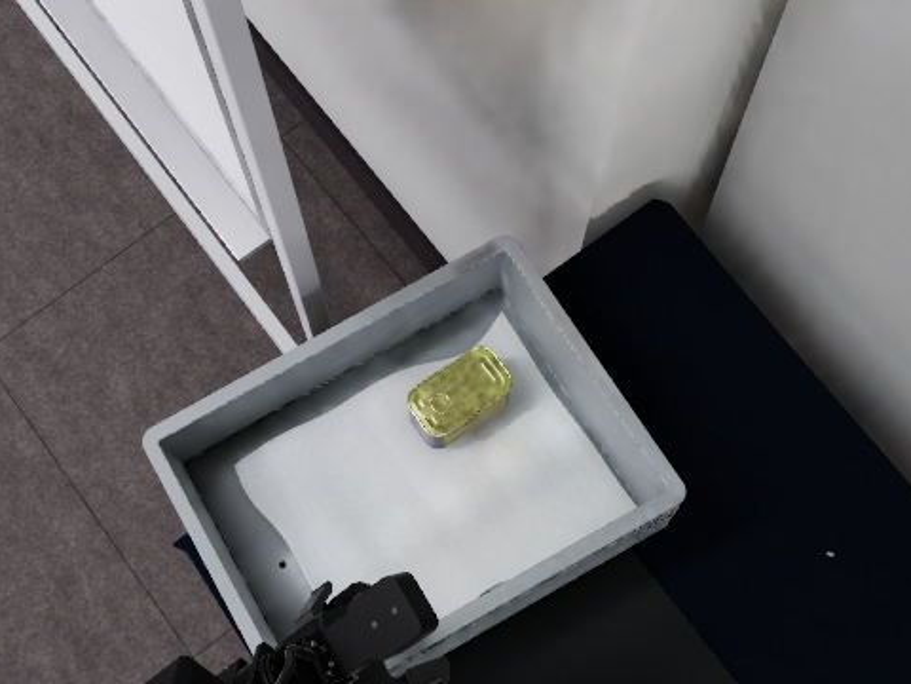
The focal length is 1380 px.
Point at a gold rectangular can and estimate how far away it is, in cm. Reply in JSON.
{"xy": [458, 390], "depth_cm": 130.7}
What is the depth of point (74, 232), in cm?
226.8
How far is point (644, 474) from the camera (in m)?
1.242
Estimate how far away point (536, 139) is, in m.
1.425
